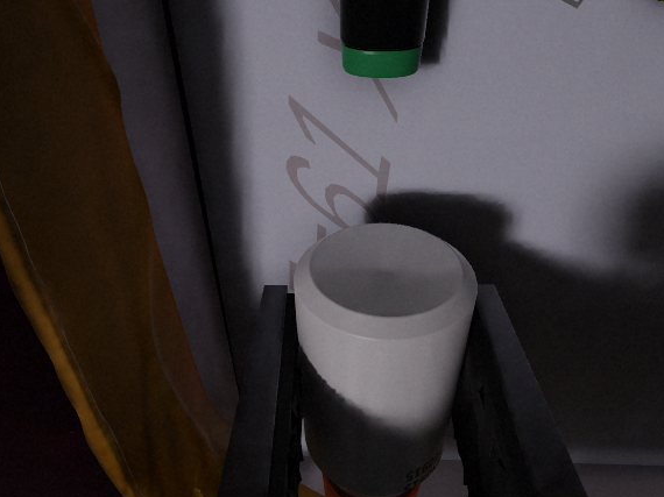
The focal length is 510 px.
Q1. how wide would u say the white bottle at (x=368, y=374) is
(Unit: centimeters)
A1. 2.5 centimeters

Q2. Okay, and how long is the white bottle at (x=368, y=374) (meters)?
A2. 0.048 meters

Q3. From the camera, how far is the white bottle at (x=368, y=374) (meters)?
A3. 0.071 meters

